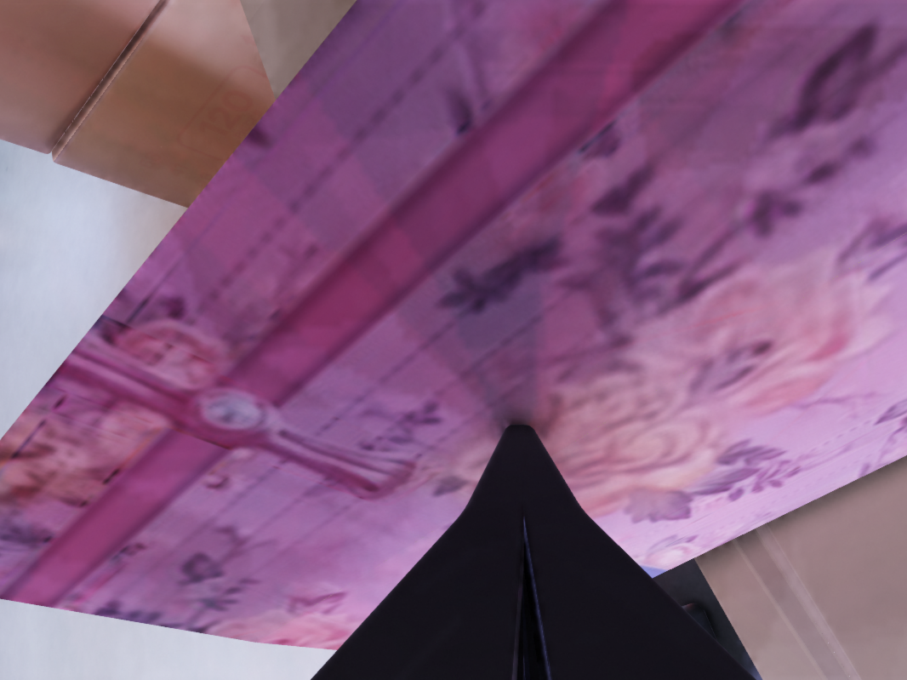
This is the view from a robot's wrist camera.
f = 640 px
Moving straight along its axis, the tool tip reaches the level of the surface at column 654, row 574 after 3 centimeters.
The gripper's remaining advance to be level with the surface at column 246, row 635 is 1 centimeter.
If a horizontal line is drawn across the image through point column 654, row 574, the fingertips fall above it.
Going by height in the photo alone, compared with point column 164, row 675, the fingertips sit higher.
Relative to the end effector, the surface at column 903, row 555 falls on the right.
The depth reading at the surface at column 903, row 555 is 16 centimeters.
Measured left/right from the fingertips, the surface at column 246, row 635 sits 7 centimeters to the left.
